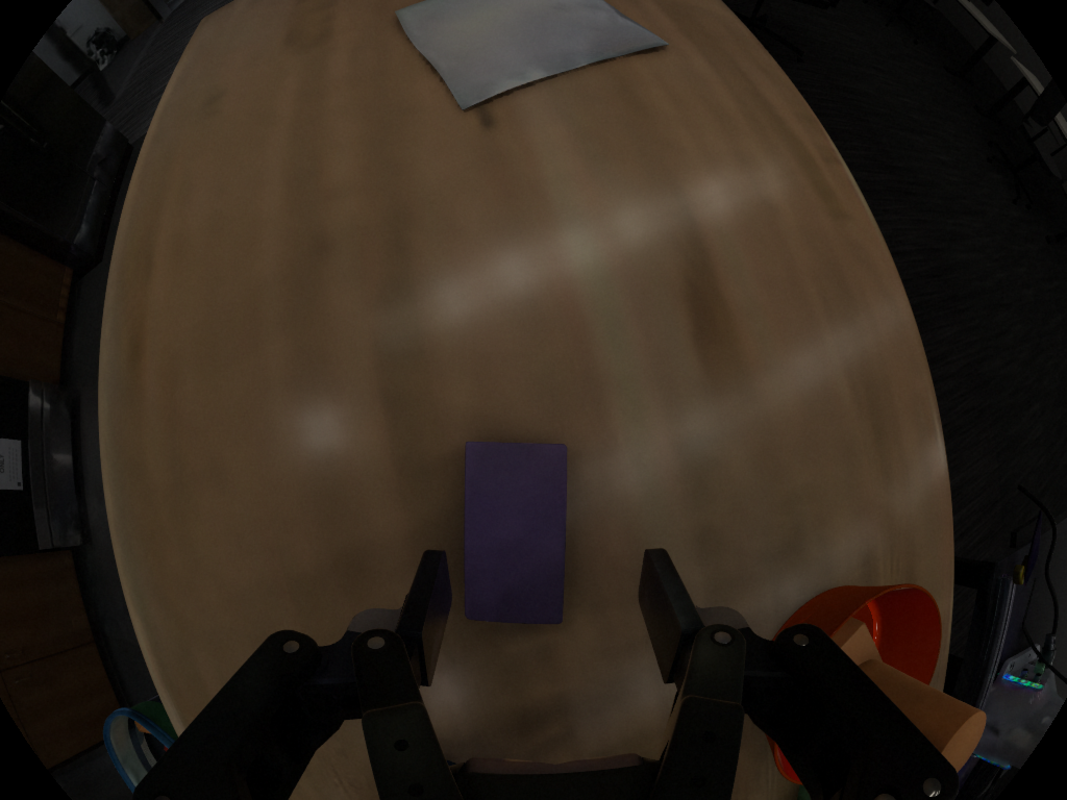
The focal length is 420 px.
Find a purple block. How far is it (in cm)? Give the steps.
Position in the image: (517, 491)
Opposite edges: (463, 532), (565, 533)
Size in the image = √((565 − 463)² + (533 − 532)²) = 102 px
Actual size ≈ 3.8 cm
Distance from the camera = focal length × actual size ÷ size in the image = 420 × 3.8 ÷ 102 = 15.6 cm
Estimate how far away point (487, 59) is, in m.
0.227
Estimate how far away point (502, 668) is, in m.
0.179
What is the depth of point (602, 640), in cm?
18.0
